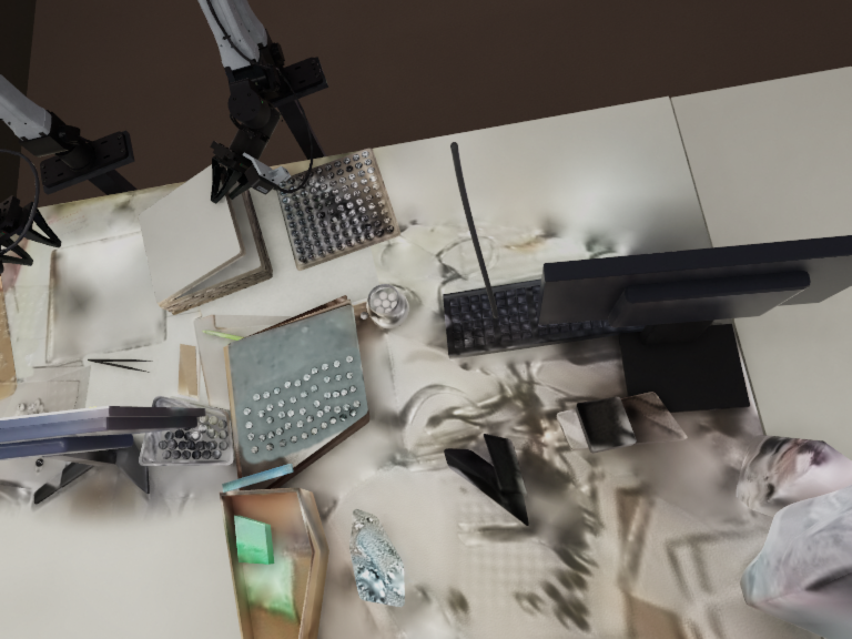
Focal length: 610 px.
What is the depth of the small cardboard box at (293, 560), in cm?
95.5
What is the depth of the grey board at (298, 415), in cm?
111.8
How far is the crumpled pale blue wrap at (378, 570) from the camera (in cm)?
90.9
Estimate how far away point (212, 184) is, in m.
1.16
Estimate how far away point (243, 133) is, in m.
1.13
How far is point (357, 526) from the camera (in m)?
0.99
